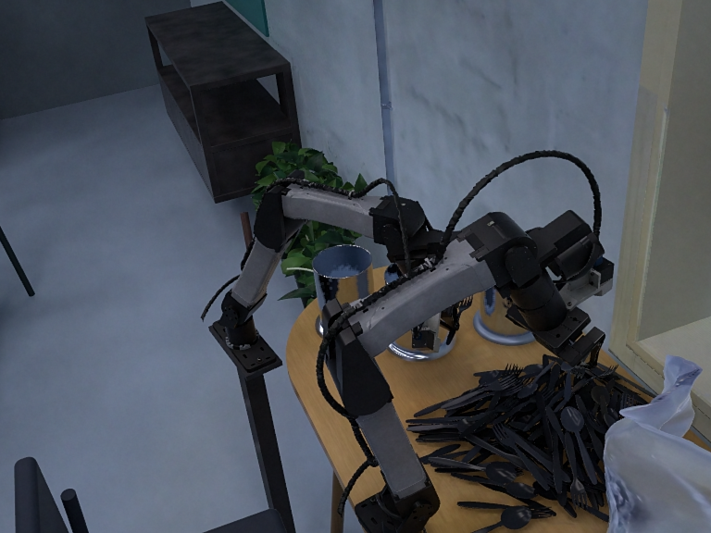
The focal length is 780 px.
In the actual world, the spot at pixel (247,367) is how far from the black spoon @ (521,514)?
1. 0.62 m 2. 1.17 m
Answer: 1
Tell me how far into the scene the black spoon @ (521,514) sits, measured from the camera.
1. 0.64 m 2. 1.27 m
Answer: 2
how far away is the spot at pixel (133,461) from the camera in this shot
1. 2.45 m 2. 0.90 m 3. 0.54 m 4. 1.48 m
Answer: 1
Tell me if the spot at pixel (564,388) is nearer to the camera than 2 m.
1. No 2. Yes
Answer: 2
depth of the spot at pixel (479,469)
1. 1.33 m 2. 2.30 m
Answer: 1
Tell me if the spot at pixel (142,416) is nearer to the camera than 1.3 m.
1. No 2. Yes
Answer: 1
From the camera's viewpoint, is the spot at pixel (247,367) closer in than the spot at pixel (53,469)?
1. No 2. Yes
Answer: 2
